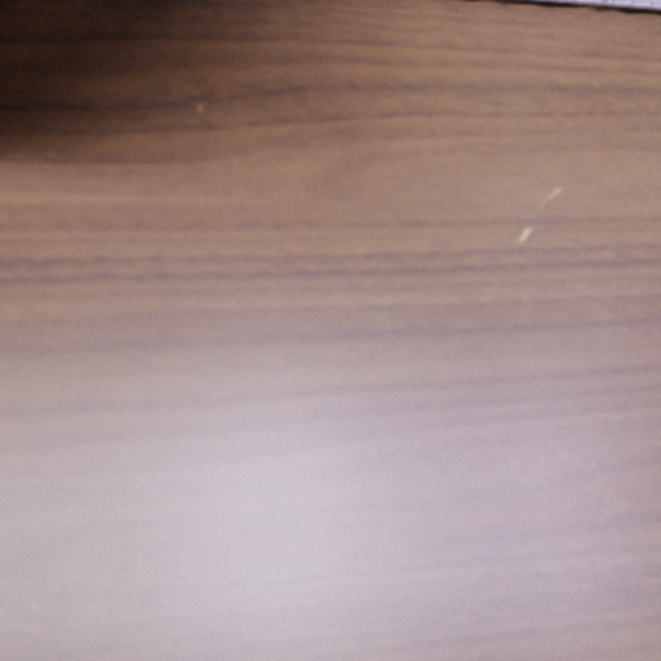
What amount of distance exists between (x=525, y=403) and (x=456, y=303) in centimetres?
3.1

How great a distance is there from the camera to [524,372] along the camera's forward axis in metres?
0.311

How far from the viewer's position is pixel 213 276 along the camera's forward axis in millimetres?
294

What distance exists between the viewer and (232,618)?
10.34 inches

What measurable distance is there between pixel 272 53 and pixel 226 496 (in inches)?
4.98

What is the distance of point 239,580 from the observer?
266mm

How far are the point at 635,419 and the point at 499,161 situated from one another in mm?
79

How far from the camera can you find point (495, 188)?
33.2 cm

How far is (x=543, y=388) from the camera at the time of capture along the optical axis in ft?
1.019

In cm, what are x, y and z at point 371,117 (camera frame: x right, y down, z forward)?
(1.1, -5.9, 32.9)

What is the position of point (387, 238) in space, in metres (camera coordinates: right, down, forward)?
(0.015, -0.024, 0.315)

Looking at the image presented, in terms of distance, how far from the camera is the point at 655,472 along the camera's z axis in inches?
12.23

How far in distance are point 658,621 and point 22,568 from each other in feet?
0.489

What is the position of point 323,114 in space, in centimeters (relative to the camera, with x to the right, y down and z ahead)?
(-0.2, -5.9, 32.5)

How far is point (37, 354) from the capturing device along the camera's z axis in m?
0.272

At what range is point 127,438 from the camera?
0.271 meters
